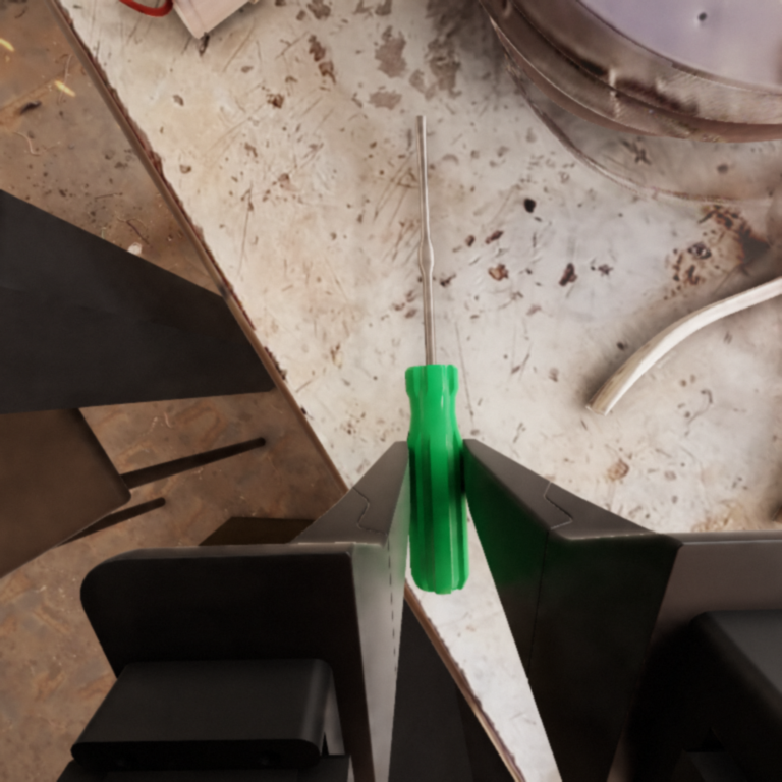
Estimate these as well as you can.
1. To get the tool pointing straight at the curved white rod, which way do I go and by how much?
Right by 0.089 meters; up by 0.034 meters
2. Is the curved white rod still farther away than 0.07 meters along the line the tool tip is pointing?
No
